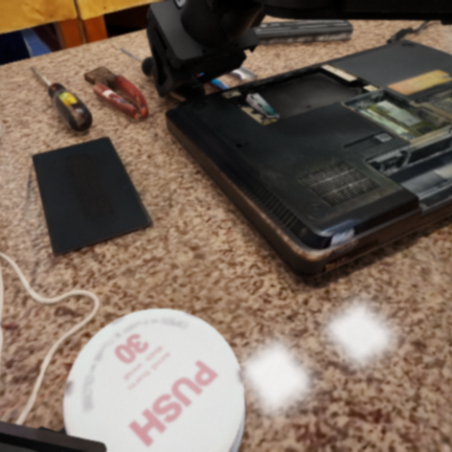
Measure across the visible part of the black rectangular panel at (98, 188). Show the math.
Physical span ≈ 8.0 cm
Edge pixels: (43, 206), (130, 178)
Apparent span = √((130 - 43)² + (206 - 178)²) = 91 px
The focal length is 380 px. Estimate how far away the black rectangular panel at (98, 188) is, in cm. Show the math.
Distance from the camera = focal length × physical span / apparent span = 380 × 8.0 / 91 = 33.4 cm
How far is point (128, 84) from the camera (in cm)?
45.1
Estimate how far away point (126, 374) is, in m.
0.121
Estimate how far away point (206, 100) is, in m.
0.386
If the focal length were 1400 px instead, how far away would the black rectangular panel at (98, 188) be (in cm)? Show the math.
Distance from the camera = focal length × physical span / apparent span = 1400 × 8.0 / 91 = 123.1 cm
